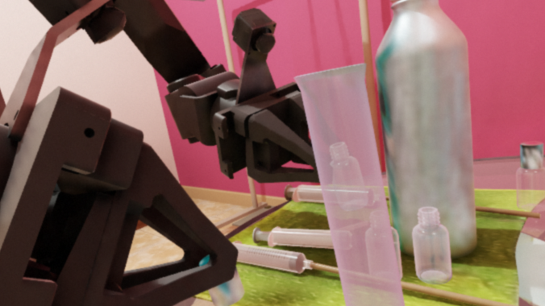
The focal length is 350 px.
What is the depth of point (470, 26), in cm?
146.6
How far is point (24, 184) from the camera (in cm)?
7.8
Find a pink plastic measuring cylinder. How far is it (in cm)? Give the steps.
Location: (349, 214)
Edge pixels: (325, 211), (385, 201)
Apparent size = √((385 − 325)² + (211 − 201)²) = 61 px
Actual size ≈ 2.0 cm
Distance from the camera = focal length × actual size / apparent size = 350 × 2.0 / 61 = 11.5 cm
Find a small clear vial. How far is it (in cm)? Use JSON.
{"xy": [531, 192], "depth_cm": 31.7}
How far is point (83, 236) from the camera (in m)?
0.104
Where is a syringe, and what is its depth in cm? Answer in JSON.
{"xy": [291, 239], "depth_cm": 33.8}
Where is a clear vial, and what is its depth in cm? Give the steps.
Location: (426, 258)
Edge pixels: (427, 207), (435, 284)
Apparent size = √((435 − 427)² + (284 − 207)²) = 77 px
Actual size ≈ 5.3 cm
Distance from the camera = focal length × actual size / apparent size = 350 × 5.3 / 77 = 24.1 cm
